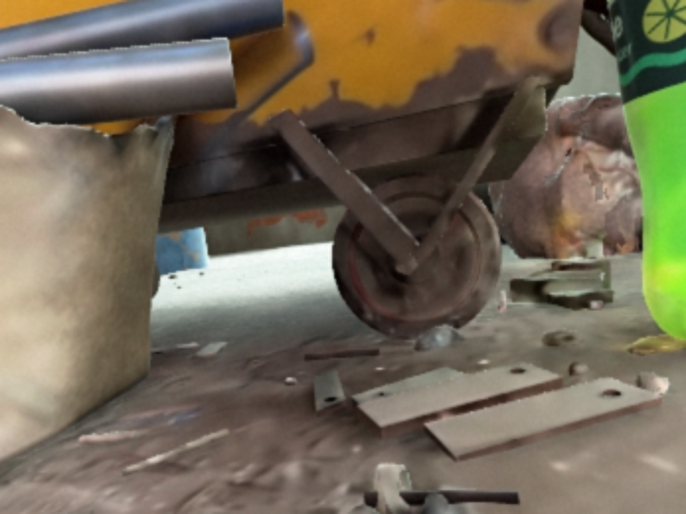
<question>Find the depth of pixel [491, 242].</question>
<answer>I'd estimate 273 millimetres.</answer>
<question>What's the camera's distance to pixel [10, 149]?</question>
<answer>159 millimetres, roughly.</answer>
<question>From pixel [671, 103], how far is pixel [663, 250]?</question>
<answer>58 millimetres</answer>
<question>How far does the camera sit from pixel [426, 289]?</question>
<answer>Estimated at 294 millimetres.</answer>
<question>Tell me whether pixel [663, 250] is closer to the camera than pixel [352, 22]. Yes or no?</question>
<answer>Yes.</answer>
